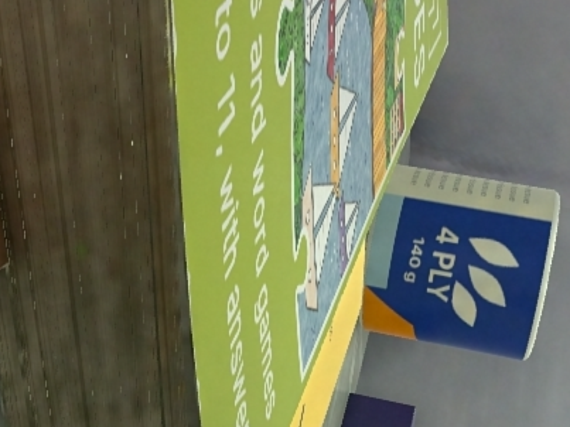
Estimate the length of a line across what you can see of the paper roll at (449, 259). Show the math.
Physical size ≈ 10.4 cm
Opposite edges: (366, 244), (548, 277)
Apparent size = √((548 - 366)² + (277 - 244)²) = 185 px
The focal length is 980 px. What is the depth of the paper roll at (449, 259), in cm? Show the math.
Depth = focal length · physical size / apparent size = 980 · 10.4 / 185 = 55.1 cm
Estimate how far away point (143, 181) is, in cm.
9.9
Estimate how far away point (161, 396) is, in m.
0.117
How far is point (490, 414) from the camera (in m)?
0.658
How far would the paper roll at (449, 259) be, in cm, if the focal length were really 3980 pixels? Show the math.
Depth = focal length · physical size / apparent size = 3980 · 10.4 / 185 = 223.7 cm
